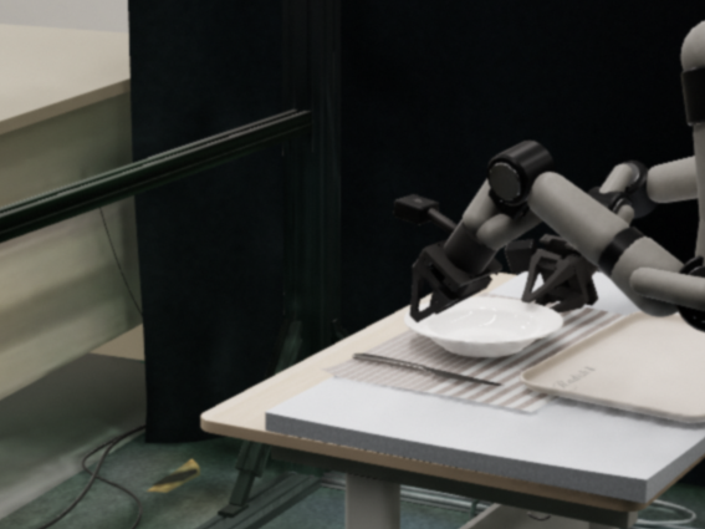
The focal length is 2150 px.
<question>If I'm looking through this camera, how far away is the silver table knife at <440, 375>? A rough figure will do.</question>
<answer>Approximately 2.7 metres.</answer>
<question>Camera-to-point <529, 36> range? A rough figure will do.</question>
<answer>Depth: 4.1 metres.</answer>
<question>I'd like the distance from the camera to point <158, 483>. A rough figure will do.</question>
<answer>4.2 metres from the camera.</answer>
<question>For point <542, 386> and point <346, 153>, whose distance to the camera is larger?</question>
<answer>Point <346, 153> is farther.</answer>
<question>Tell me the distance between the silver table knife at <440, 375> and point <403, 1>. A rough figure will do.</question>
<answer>I get 1.6 metres.</answer>
